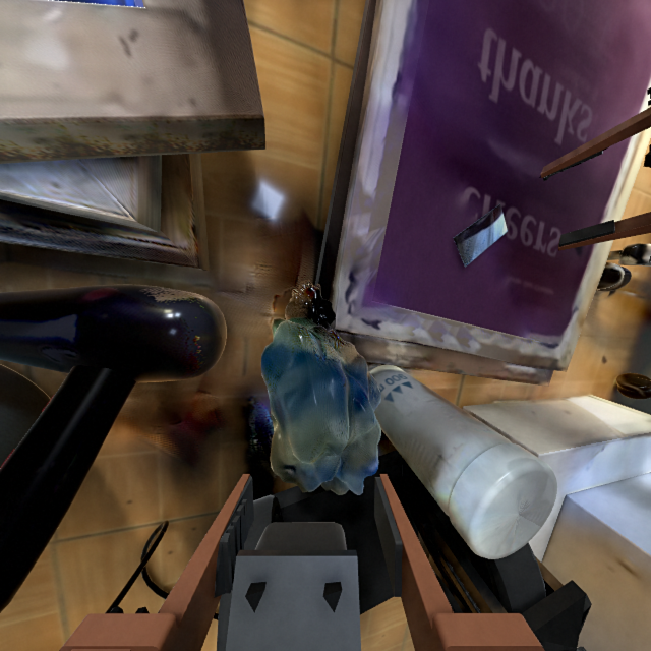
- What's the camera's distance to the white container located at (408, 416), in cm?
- 22.6 centimetres
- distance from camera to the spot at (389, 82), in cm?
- 21.5 centimetres
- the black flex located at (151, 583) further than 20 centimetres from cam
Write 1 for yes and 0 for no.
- 1
